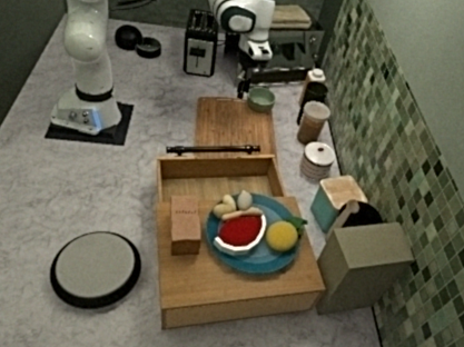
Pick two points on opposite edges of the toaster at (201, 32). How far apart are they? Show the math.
Physical size ≈ 27.8 cm
Edge pixels: (196, 75), (204, 10)
Size in the image = √((204 − 196)² + (75 − 10)²) = 65 px
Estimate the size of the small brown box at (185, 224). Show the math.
Physical size ≈ 14.8 cm
Edge pixels: (185, 196), (185, 254)
Size in the image = 254 − 196 = 58 px
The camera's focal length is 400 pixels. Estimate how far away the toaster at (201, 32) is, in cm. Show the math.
Distance from the camera = focal length × physical size / size in the image = 400 × 27.8 / 65 = 171.1 cm
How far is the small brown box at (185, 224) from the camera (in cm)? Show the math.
Distance from the camera = focal length × physical size / size in the image = 400 × 14.8 / 58 = 102.1 cm
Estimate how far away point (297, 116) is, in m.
1.68
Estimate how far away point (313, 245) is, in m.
1.26
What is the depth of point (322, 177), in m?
1.44
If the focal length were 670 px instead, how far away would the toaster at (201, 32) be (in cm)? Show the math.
Distance from the camera = focal length × physical size / size in the image = 670 × 27.8 / 65 = 286.6 cm
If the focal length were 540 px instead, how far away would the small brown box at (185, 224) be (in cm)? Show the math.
Distance from the camera = focal length × physical size / size in the image = 540 × 14.8 / 58 = 137.8 cm
